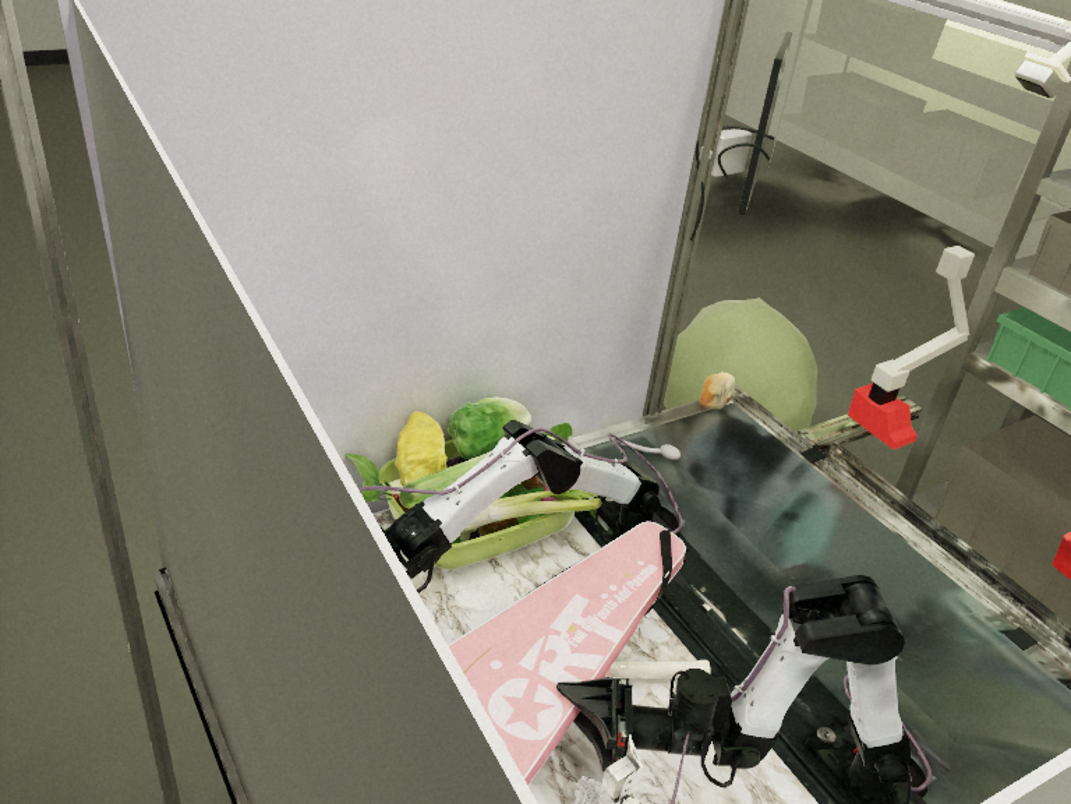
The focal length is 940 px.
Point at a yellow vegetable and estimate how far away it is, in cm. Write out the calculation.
Position in the image: (427, 459)
Edge pixels: (397, 452), (443, 439)
Size in the image = sqrt((443 - 397)^2 + (452 - 439)^2) = 48 px
Actual size ≈ 8.7 cm
Distance = focal length * actual size / size in the image = 940 * 8.7 / 48 = 170.4 cm
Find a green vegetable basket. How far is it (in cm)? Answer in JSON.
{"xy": [516, 538], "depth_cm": 170.5}
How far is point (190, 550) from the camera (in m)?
1.254
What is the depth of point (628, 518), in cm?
176.1
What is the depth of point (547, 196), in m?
1.669
